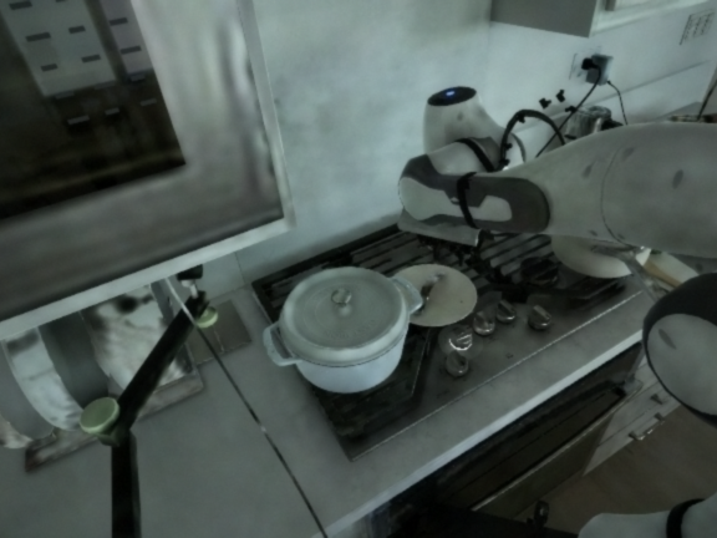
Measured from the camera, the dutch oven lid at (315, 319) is 807 mm away.
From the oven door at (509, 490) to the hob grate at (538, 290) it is 427 mm.
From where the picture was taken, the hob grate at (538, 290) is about 992 mm away.
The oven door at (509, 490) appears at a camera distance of 946 mm.
